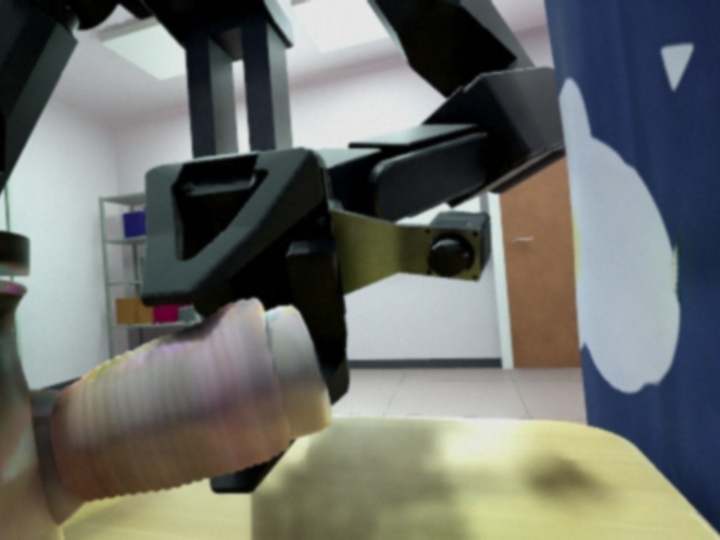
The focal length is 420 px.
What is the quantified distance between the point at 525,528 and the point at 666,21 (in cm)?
21.4

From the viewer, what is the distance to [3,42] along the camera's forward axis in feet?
1.696

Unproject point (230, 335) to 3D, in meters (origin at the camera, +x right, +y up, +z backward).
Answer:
(-0.032, -0.016, -0.101)

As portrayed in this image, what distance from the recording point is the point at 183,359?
0.321 feet

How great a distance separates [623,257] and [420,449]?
0.531ft

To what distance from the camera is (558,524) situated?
0.569ft

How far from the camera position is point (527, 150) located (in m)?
0.361

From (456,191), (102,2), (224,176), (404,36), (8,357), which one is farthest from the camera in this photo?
(102,2)

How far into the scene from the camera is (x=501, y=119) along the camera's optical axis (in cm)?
36.4

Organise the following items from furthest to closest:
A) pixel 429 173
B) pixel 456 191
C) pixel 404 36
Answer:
pixel 404 36 > pixel 456 191 > pixel 429 173

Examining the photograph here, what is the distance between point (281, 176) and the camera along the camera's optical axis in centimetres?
14.3

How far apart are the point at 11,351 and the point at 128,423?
1.29 inches

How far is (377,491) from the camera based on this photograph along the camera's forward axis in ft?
0.668

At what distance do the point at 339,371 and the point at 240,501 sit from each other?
8.1 centimetres

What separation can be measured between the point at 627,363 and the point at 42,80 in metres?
0.749

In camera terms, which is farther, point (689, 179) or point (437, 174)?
point (437, 174)

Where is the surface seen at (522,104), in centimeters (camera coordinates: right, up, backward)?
(14.1, 14.5, -38.4)

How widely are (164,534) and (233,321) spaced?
0.131 metres

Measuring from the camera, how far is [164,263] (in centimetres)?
11.5

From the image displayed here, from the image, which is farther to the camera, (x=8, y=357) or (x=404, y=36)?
(x=404, y=36)

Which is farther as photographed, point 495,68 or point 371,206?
point 495,68

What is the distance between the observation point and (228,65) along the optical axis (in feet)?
2.177

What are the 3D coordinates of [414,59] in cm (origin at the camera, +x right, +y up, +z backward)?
(6.1, 24.3, -49.5)
